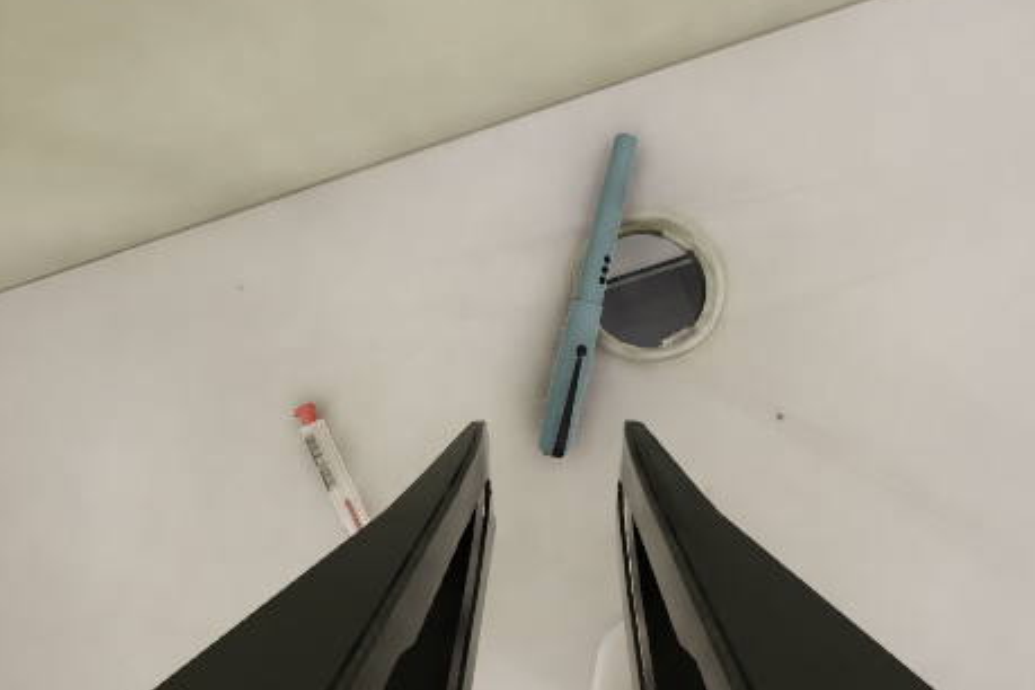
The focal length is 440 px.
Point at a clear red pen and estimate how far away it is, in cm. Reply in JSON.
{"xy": [348, 503], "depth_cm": 18.9}
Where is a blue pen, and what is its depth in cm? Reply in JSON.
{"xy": [625, 147], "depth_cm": 19.4}
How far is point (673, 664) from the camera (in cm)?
7.1
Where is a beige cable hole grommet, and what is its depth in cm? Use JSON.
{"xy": [677, 226], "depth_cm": 19.9}
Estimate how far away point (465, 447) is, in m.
0.083
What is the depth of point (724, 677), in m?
0.038
